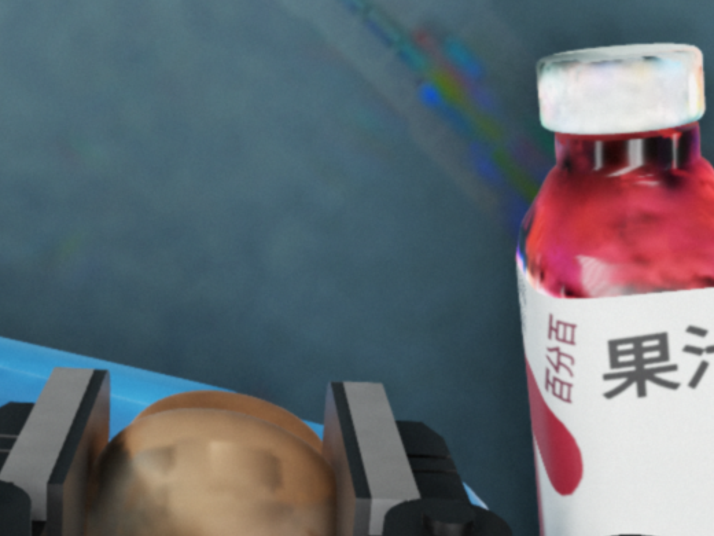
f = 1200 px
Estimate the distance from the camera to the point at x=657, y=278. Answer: The camera is 28 centimetres from the point at x=657, y=278.
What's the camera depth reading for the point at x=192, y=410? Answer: That's 14 centimetres.
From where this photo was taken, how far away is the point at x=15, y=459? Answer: Roughly 12 centimetres from the viewpoint.
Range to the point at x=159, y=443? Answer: About 13 centimetres from the camera.
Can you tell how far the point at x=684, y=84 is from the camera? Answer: The depth is 28 centimetres.
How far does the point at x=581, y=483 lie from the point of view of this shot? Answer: Somewhere near 29 centimetres.
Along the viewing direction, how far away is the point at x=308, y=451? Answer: The camera is 14 centimetres from the point at x=308, y=451.
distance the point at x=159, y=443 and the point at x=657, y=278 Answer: Estimated: 17 centimetres.
